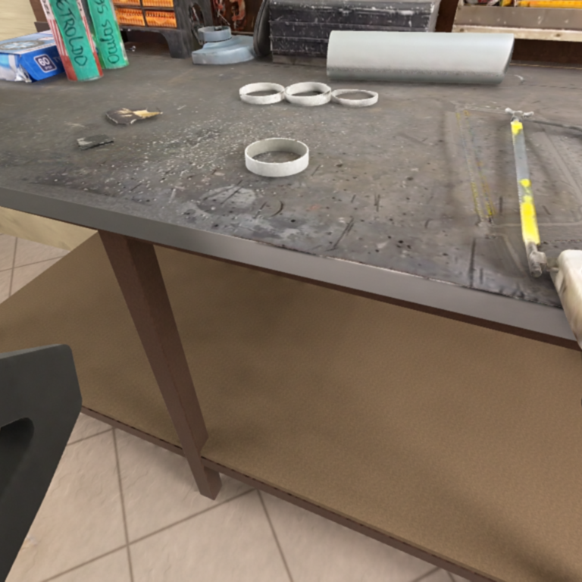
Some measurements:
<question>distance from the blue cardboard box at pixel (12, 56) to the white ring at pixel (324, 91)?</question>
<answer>Approx. 0.592 metres</answer>
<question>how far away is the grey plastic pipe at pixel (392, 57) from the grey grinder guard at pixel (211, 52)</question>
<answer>Approx. 0.379 metres</answer>
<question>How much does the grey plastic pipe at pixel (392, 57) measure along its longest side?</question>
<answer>Approx. 0.297 metres</answer>
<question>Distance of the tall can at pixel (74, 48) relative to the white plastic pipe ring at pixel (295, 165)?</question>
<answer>Approx. 0.580 metres</answer>
